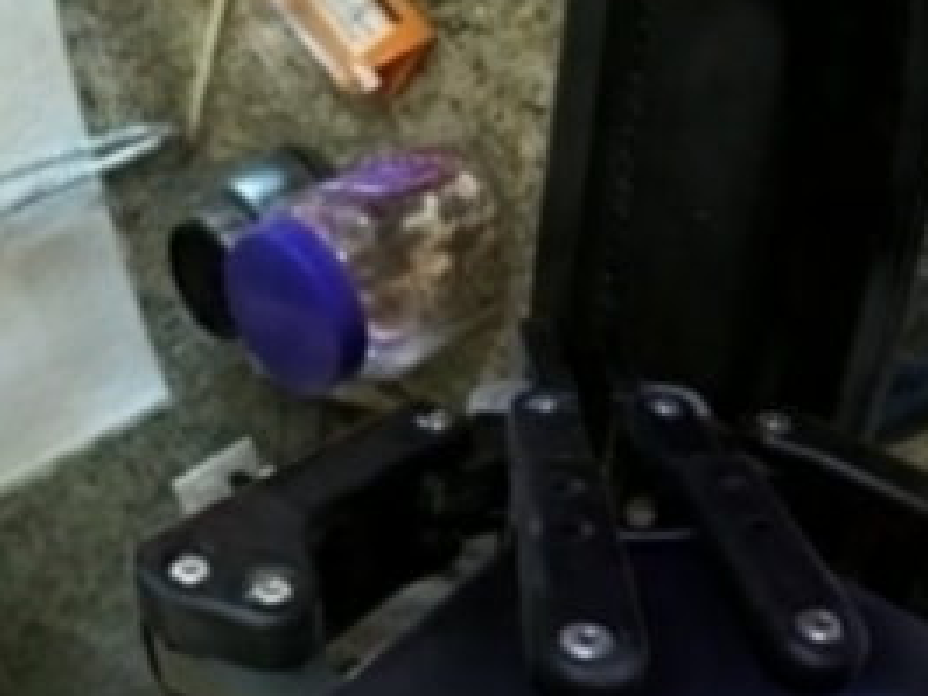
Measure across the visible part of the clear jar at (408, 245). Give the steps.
True span ~ 13.8 cm
Edge pixels: (359, 168), (462, 331)
Span in the image = sqrt((462 - 359)**2 + (331 - 168)**2) = 193 px
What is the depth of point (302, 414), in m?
0.942
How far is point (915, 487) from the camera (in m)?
0.098
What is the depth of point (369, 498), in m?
0.102
